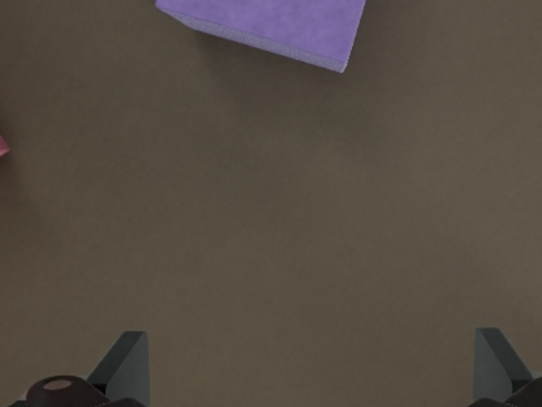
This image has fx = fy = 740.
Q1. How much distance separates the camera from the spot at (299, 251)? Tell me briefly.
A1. The z-distance from the camera to the spot at (299, 251) is 29.9 cm.

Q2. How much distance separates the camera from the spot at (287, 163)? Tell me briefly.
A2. The z-distance from the camera to the spot at (287, 163) is 29.5 cm.

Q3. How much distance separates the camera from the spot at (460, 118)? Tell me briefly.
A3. The z-distance from the camera to the spot at (460, 118) is 28.8 cm.

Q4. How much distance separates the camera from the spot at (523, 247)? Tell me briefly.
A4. The z-distance from the camera to the spot at (523, 247) is 29.2 cm.

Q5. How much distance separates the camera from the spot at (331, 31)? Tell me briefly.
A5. The z-distance from the camera to the spot at (331, 31) is 22.7 cm.

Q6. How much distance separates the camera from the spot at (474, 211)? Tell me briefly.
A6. The z-distance from the camera to the spot at (474, 211) is 29.2 cm.

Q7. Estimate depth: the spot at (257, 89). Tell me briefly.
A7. The camera is separated from the spot at (257, 89) by 29.2 cm.

